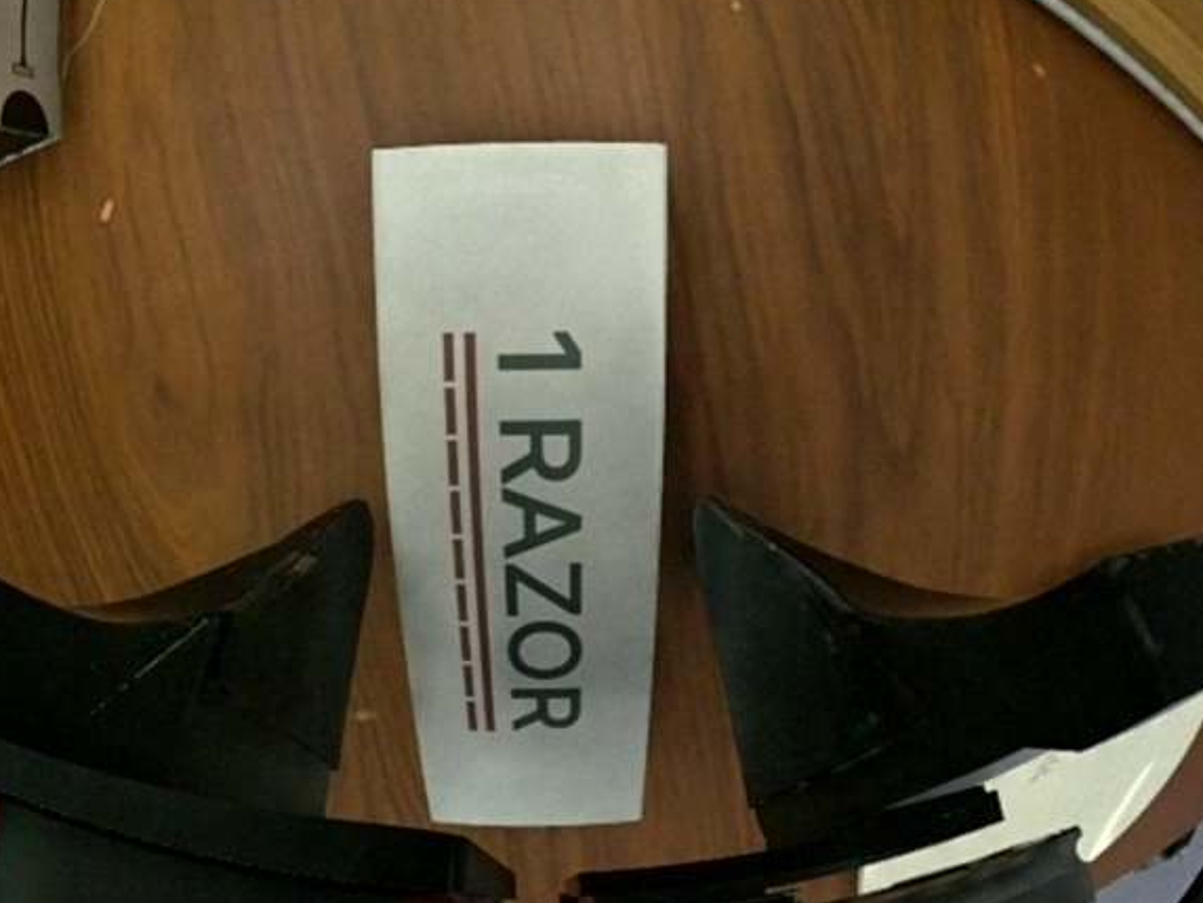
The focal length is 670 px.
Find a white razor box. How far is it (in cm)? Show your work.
Pixel: (537, 588)
Edges: (387, 484), (661, 484)
Size in pixels = 661 − 387 = 274 px
True size ≈ 5.5 cm
Distance = focal length × true size / size in pixels = 670 × 5.5 / 274 = 13.4 cm
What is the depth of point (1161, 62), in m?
0.132
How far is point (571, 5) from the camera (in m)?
0.146
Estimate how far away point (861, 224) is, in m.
0.157
